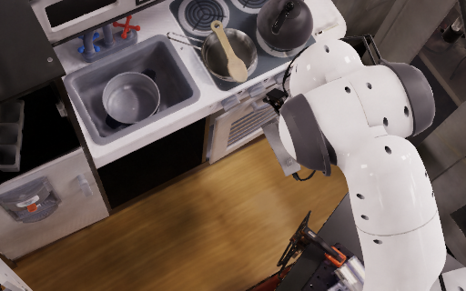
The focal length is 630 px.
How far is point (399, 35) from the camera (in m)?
1.836
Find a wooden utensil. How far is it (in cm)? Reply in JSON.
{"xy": [237, 71], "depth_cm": 136.4}
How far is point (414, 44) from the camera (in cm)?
179.2
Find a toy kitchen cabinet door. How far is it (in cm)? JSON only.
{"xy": [50, 211], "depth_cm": 141.0}
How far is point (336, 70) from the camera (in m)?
0.913
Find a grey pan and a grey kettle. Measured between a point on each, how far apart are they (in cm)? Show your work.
Grey pan: at (137, 103), depth: about 143.0 cm
Grey kettle: at (289, 38), depth: about 137.8 cm
Offset across the image: about 36.7 cm
Depth offset = 143.0 - 137.8 = 5.2 cm
Distance = sqrt(offset across the image^2 + depth offset^2) = sqrt(36.7^2 + 5.2^2) = 37.1 cm
